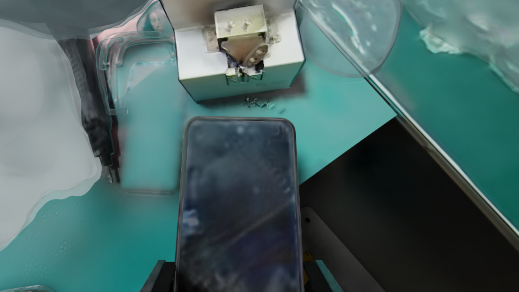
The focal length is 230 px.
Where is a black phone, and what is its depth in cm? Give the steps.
Location: (239, 200)
Edges: (177, 230), (301, 230)
Span in pixels = 301 - 177 = 124 px
Actual span ~ 7.9 cm
Depth = focal length * actual span / span in pixels = 230 * 7.9 / 124 = 14.7 cm
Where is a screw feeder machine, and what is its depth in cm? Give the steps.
Location: (211, 3)
Edges: (159, 0), (298, 0)
Span in pixels = 298 - 159 = 139 px
Actual span ~ 12.5 cm
Depth = focal length * actual span / span in pixels = 230 * 12.5 / 139 = 20.7 cm
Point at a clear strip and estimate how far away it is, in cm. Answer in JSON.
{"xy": [162, 35], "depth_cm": 29.8}
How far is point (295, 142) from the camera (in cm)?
16.0
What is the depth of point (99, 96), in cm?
28.3
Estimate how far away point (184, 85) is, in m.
0.24
